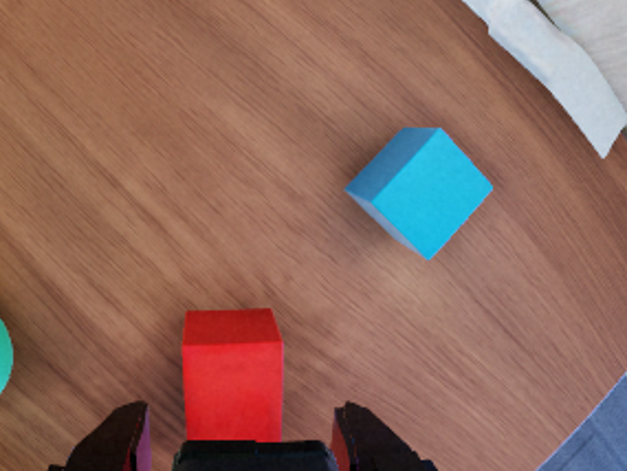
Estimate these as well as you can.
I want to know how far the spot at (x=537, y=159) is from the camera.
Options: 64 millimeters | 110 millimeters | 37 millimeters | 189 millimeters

189 millimeters

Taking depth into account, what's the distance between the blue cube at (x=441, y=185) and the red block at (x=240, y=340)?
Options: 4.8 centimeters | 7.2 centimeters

7.2 centimeters

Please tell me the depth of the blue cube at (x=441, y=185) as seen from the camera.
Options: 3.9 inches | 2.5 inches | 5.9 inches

5.9 inches

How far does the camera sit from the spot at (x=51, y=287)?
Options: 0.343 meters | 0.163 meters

0.163 meters

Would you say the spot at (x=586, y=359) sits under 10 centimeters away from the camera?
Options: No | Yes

No

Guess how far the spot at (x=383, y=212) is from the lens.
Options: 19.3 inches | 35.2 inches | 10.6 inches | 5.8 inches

5.8 inches

